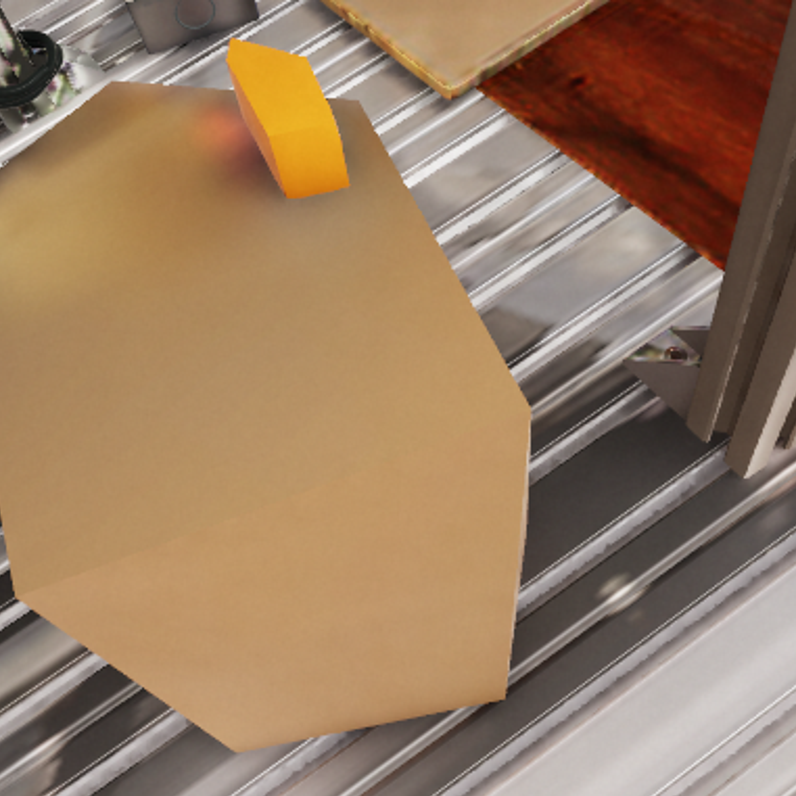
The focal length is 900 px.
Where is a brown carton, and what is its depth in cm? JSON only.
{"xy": [295, 418], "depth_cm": 18.6}
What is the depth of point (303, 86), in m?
0.204
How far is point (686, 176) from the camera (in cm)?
40.8
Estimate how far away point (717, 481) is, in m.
0.339
